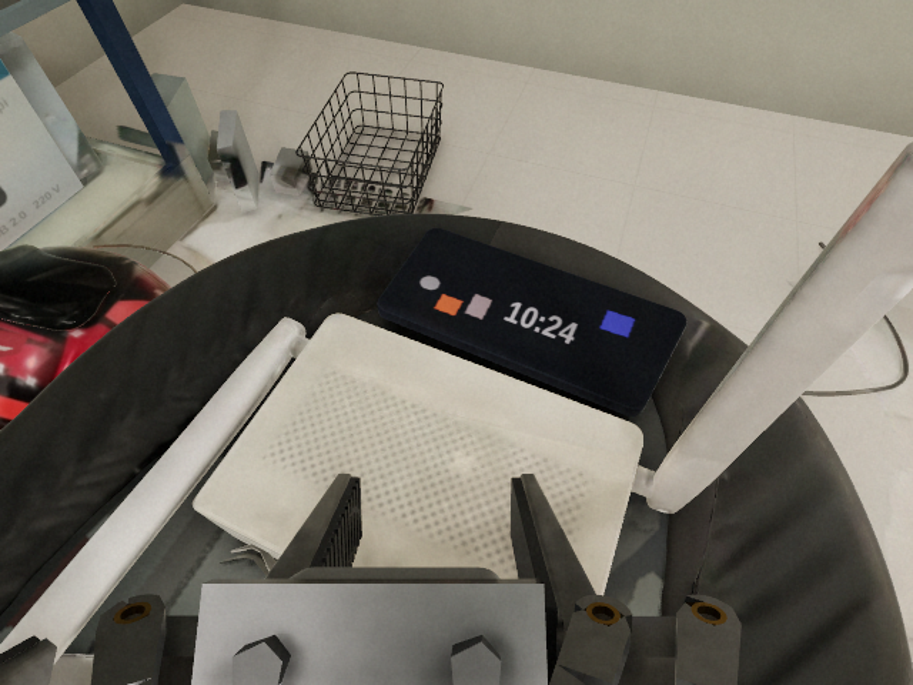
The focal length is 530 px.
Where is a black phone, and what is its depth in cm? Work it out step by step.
Location: (448, 270)
Opposite edges: (403, 263), (664, 368)
Span in pixels = sqrt((664 - 403)^2 + (368 - 263)^2) = 281 px
True span ≈ 14.6 cm
Distance from the camera = focal length * true span / span in pixels = 530 * 14.6 / 281 = 27.5 cm
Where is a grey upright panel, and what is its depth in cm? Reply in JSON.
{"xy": [238, 156], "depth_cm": 87.6}
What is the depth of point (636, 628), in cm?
9.9
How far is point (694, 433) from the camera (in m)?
0.17
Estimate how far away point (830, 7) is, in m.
0.99
